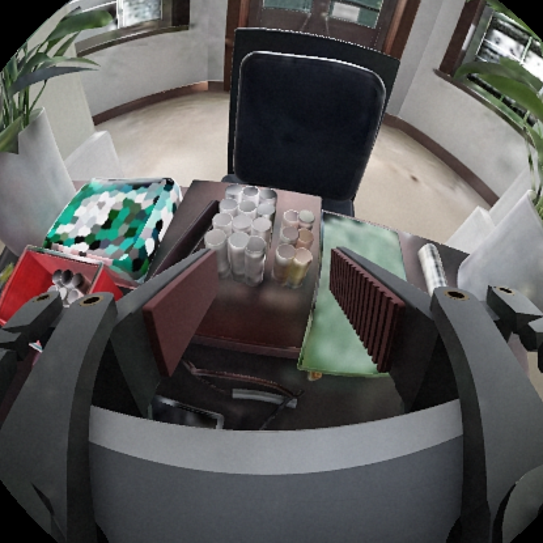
(1) Figure out whether the green plant located at 522,246 lies left or right of the hand.
Solution: right
(2) To center the dark cable on the gripper's axis, what sideways and vertical motion is required, in cm? Number only. Use signs: + is right and down.
Solution: -6.5, 10.4
(3) is the microphone more right than the gripper fingers
Write 1 for yes and 0 for no.
Solution: 1
(4) Should you shift left or right to be lined up with pixel 139,254?
Solution: left
